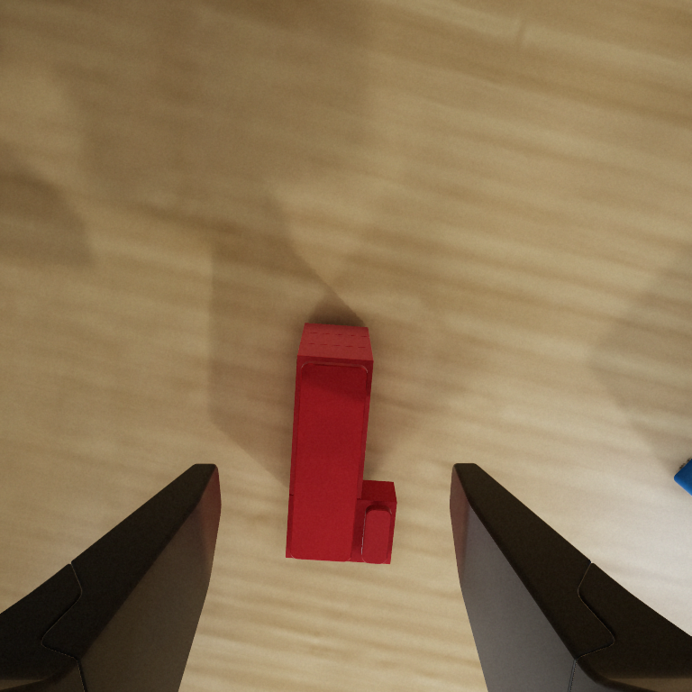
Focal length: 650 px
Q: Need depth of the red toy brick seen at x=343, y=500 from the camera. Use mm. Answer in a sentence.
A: The depth is 141 mm.
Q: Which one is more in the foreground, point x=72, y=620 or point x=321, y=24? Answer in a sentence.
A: Point x=72, y=620 is closer to the camera.
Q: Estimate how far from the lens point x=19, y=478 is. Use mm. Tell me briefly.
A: About 173 mm from the camera.
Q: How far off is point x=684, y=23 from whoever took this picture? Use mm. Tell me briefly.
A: Roughly 144 mm from the viewpoint.
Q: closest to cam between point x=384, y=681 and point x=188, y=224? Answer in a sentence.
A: Point x=188, y=224 is closer.
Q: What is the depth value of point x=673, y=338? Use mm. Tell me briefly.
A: Approximately 164 mm.
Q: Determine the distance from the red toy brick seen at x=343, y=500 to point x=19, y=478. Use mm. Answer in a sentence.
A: It's about 92 mm.
